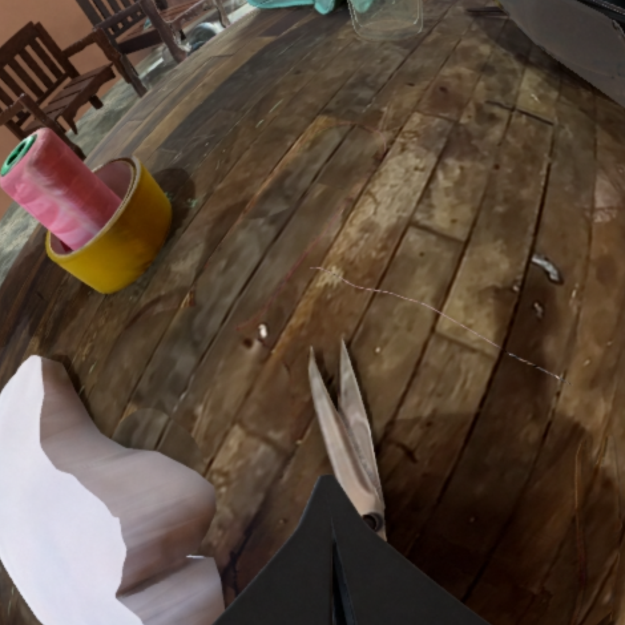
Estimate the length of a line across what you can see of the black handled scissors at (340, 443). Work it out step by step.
Real span ~ 2.1 cm
Edge pixels: (325, 448), (370, 435)
Apparent span = sqrt((370 - 325)**2 + (448 - 435)**2) = 47 px
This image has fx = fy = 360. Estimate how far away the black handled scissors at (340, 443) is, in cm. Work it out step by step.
Depth = focal length * real span / apparent span = 360 * 2.1 / 47 = 16.1 cm
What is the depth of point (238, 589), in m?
0.148
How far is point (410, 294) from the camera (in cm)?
17.9
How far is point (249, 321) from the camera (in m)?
0.195
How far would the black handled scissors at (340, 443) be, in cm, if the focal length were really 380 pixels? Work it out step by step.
Depth = focal length * real span / apparent span = 380 * 2.1 / 47 = 17.0 cm
